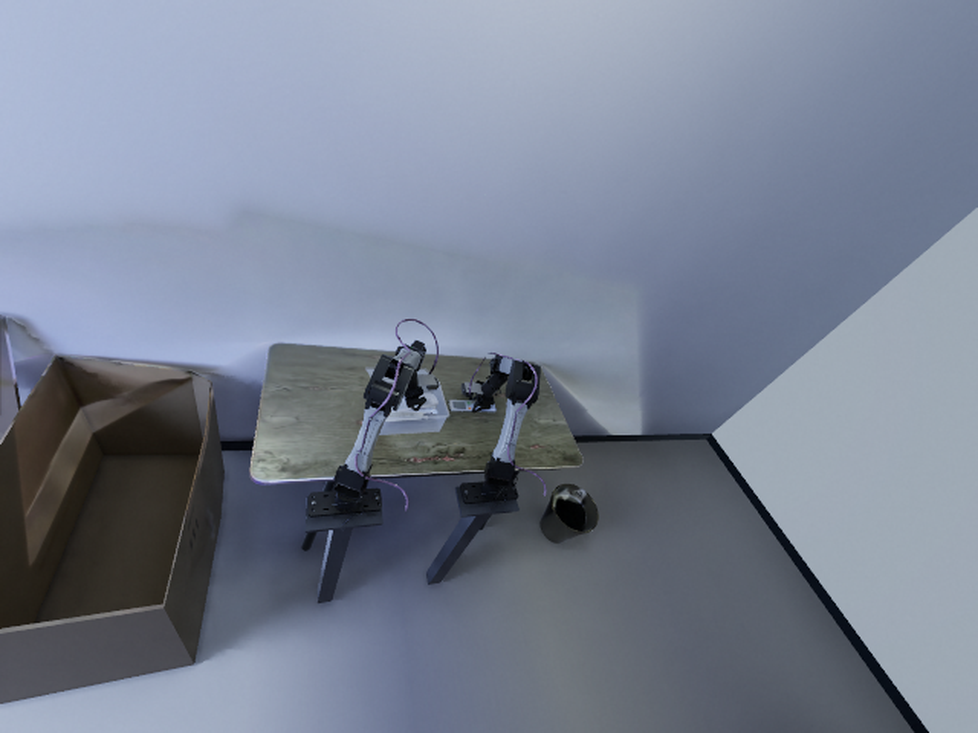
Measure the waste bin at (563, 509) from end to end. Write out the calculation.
Physical size: about 32.1 cm
Endpoints: (545, 537), (588, 494)
Apparent size = sqrt((588 - 545)^2 + (537 - 494)^2) = 61 px
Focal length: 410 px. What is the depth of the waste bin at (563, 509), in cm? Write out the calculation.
Distance from the camera = focal length * physical size / apparent size = 410 * 32.1 / 61 = 215.8 cm
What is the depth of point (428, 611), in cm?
177.0
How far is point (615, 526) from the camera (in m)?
2.427
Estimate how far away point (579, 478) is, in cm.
259.0
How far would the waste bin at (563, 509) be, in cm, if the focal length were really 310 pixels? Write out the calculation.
Distance from the camera = focal length * physical size / apparent size = 310 * 32.1 / 61 = 163.1 cm
